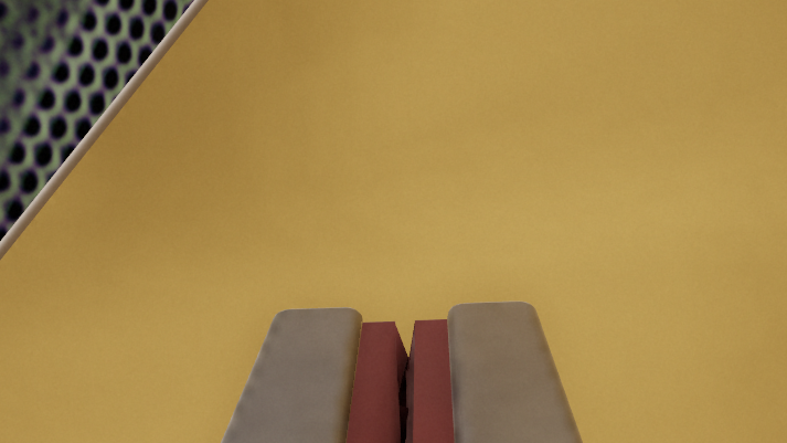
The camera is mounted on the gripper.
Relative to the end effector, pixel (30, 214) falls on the left.
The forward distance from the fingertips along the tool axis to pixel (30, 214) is 4.8 centimetres.
